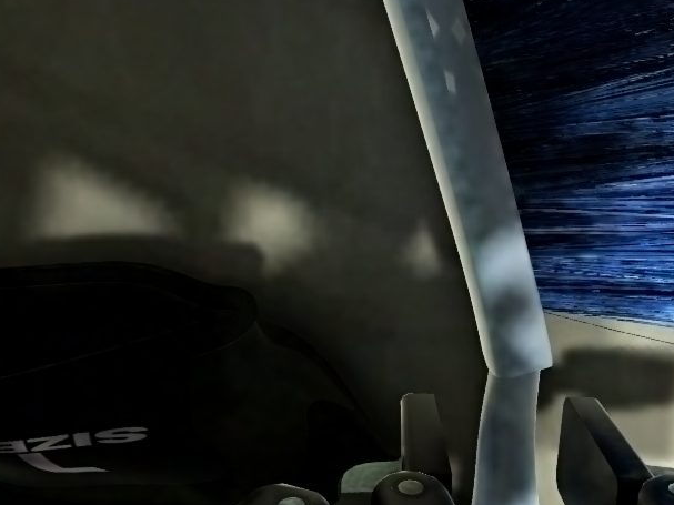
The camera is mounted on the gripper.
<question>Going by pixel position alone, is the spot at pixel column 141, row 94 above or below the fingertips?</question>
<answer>above</answer>
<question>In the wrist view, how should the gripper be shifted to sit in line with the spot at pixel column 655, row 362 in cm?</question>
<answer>right: 4.5; up: 0.5</answer>
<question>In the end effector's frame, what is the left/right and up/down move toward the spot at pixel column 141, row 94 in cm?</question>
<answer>left: 7.9; up: 6.9</answer>
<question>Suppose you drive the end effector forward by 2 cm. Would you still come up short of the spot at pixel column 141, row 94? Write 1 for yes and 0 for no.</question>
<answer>1</answer>
